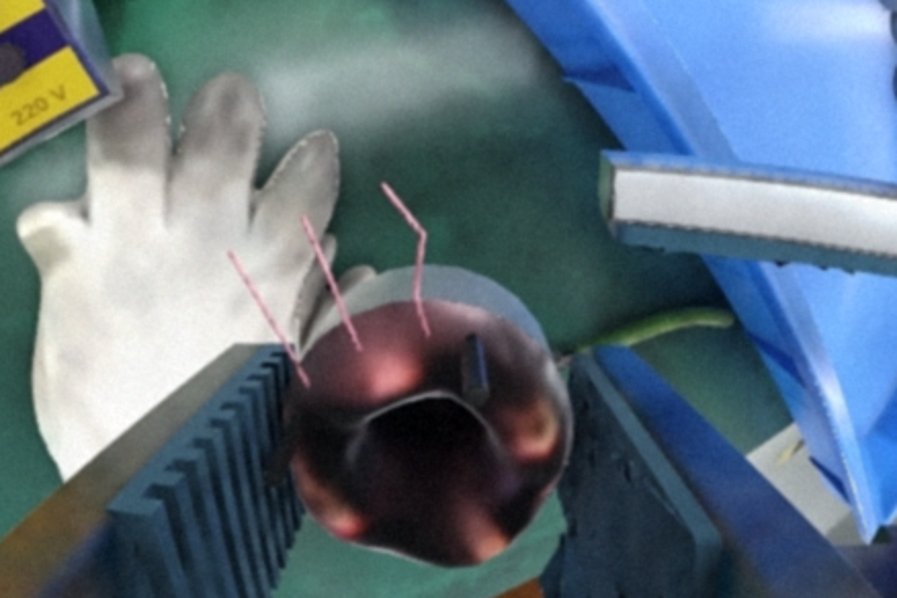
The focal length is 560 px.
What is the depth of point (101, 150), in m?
0.152
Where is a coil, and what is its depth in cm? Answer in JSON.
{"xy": [457, 447], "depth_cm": 7.6}
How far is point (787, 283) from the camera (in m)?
0.192
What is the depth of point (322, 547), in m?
0.249
